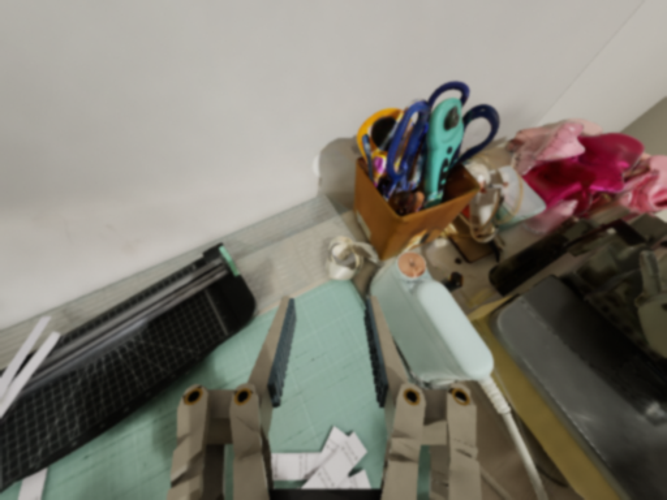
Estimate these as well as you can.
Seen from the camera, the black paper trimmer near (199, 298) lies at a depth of 333 mm.
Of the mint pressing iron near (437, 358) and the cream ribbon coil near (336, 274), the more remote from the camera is the cream ribbon coil.
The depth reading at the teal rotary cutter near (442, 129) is 264 mm.
